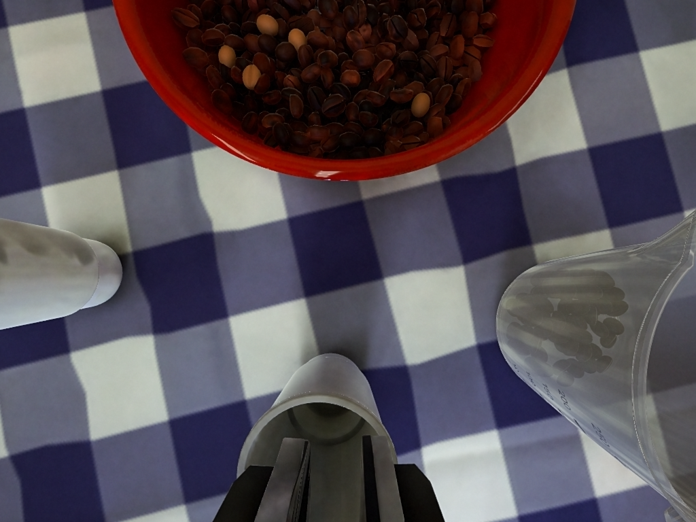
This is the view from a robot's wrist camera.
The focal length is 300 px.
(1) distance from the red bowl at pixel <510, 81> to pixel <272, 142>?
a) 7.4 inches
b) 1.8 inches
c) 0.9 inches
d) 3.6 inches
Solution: d
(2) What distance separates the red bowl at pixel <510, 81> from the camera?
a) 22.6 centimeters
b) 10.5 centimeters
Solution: b
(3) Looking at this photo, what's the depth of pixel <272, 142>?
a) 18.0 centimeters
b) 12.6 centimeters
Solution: b
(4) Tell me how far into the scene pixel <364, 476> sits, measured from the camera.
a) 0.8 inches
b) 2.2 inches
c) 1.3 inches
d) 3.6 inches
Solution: b
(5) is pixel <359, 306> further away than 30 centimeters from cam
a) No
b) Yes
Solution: a
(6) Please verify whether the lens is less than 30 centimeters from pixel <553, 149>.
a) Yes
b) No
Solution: a
